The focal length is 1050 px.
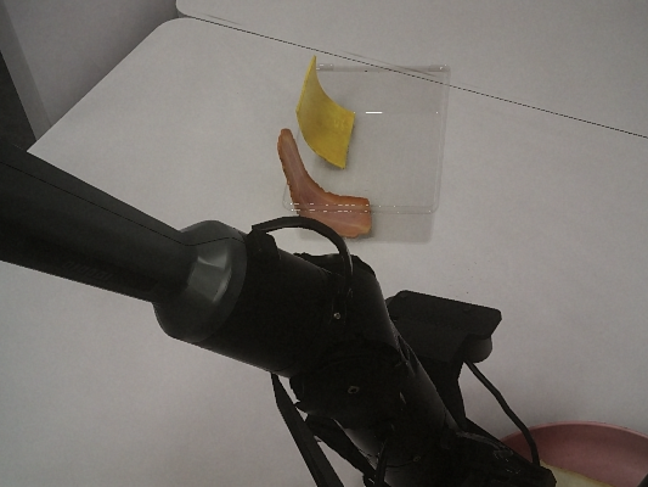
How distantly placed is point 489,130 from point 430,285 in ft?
0.663

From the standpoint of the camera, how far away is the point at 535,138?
39.05 inches

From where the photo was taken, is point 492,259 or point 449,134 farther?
point 449,134

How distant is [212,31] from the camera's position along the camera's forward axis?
116.7 cm

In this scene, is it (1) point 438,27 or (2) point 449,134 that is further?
(1) point 438,27

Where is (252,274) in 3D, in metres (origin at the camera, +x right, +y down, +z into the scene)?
(-0.032, 0.014, 0.465)

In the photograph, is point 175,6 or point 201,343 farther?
point 175,6

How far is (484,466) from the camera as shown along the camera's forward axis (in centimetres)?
61.9

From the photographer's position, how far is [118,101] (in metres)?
1.097

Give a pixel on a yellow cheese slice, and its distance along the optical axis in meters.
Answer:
[315, 106], 0.995 meters

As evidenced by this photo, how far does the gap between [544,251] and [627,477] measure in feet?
0.742

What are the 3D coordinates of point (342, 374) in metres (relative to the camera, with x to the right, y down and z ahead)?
(0.009, 0.063, 0.502)

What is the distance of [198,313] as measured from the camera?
1.500 ft

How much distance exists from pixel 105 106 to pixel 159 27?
141 millimetres

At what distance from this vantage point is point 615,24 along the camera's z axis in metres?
1.098

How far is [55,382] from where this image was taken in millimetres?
852

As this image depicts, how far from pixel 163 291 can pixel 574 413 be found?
42.8 centimetres

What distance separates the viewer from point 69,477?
0.789m
